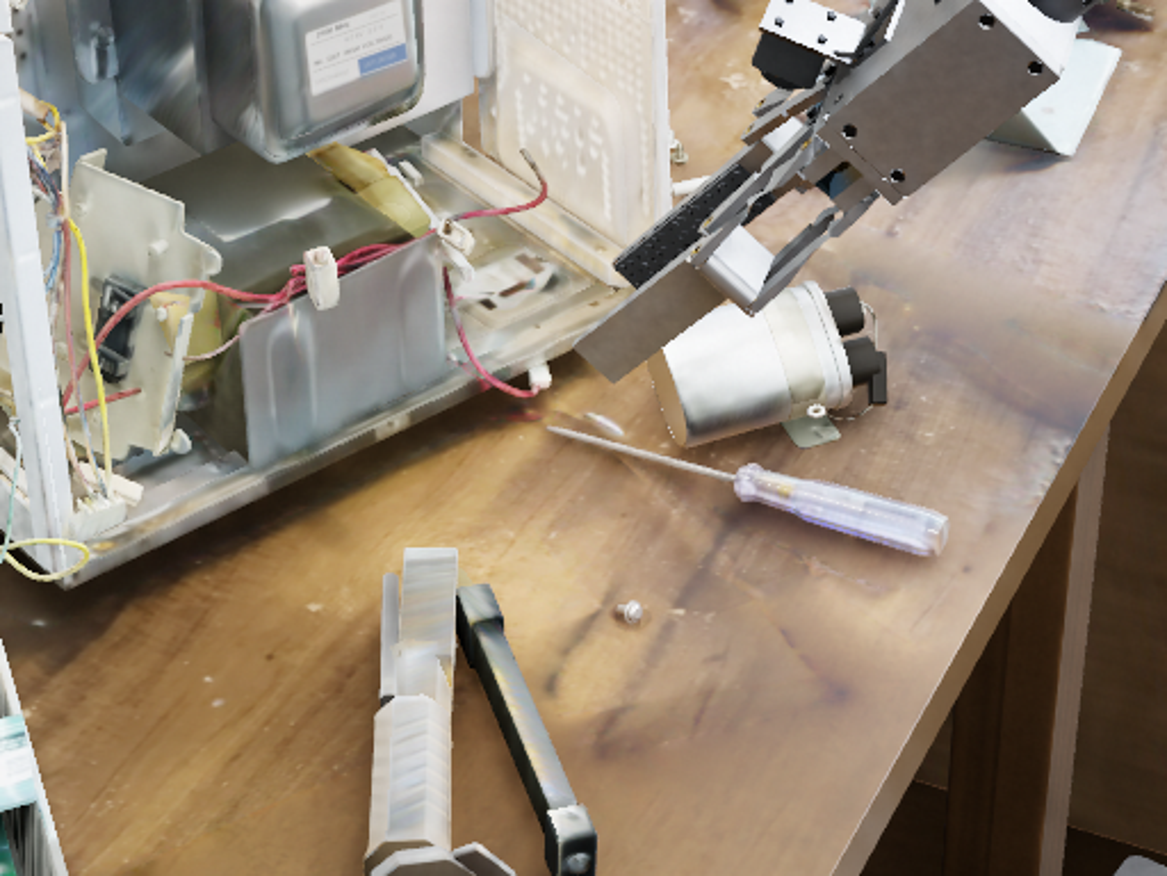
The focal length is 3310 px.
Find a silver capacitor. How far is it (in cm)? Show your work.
Pixel: (732, 366)
Opposite edges: (661, 408), (877, 344)
Apparent span = sqrt((877 - 661)^2 + (408 - 344)^2) = 225 px
Actual span: about 9.4 cm
Distance = focal length * actual span / apparent span = 3310 * 9.4 / 225 = 138.3 cm
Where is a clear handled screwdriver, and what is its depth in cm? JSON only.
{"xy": [906, 532], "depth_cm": 130.0}
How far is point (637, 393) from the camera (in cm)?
139.7
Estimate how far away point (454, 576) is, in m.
1.255
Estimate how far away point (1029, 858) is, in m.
1.943
